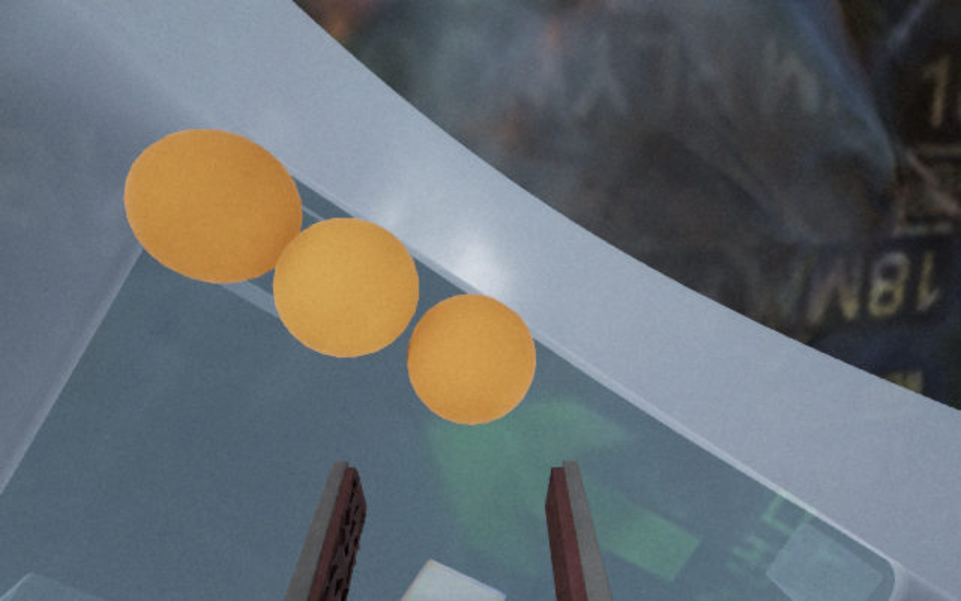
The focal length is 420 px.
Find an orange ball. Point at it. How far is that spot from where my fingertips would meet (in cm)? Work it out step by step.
Where the fingertips would meet: pixel (456, 487), depth ~ 11.0 cm
Orange ball: pixel (494, 353), depth ~ 11.4 cm
Forward = object depth - fingertip depth = 11.4 - 11.0 = 0.4 cm
Right of the fingertips ~ 1.0 cm
Down from the fingertips ~ -3.4 cm
Total distance = sqrt(forward**2 + right**2 + down**2) = sqrt(0.4**2 + 1.0**2 + (-3.4)**2) = 3.6 cm
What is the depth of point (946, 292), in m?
0.209
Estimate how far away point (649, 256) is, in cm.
17.9
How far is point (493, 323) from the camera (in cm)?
11.7
